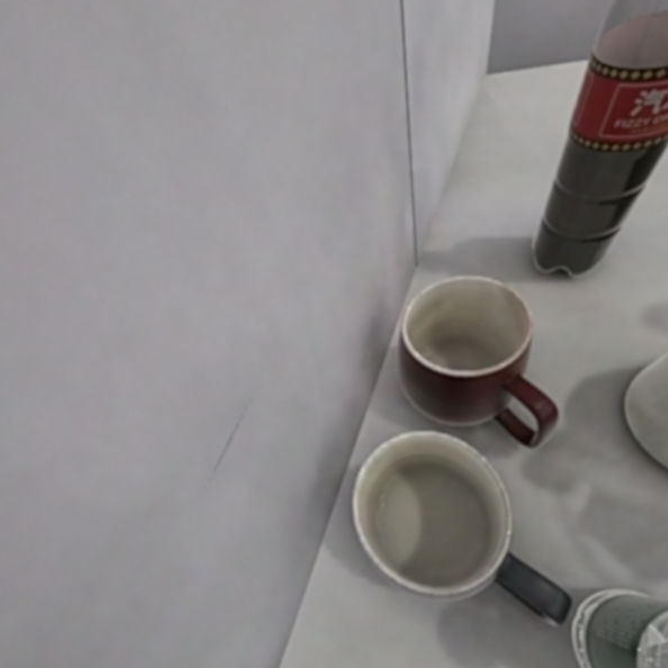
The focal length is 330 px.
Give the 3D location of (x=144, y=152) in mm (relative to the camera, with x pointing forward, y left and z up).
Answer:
(83, 45, 42)

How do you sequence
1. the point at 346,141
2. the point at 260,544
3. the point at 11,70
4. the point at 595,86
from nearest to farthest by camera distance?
1. the point at 11,70
2. the point at 260,544
3. the point at 346,141
4. the point at 595,86

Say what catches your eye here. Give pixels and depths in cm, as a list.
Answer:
- dark grey mug (438,497): 20.6 cm
- dark red mug (453,335): 27.5 cm

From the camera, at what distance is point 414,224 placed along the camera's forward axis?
0.336 metres

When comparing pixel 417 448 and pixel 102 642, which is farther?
pixel 417 448

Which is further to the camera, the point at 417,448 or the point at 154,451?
the point at 417,448

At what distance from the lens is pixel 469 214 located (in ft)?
1.319

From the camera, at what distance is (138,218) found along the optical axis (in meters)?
0.083

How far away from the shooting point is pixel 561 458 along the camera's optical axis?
9.28 inches

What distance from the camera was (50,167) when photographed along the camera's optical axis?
0.065 metres

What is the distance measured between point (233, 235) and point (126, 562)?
0.346 ft

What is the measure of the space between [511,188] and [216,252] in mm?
408

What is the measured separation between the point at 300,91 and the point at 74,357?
125 millimetres

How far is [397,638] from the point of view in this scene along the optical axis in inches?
7.72

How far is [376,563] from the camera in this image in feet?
0.498

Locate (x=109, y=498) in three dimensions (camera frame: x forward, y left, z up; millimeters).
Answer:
(81, 60, -44)

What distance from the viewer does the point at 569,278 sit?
12.63 inches

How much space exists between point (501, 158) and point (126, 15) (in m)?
0.466
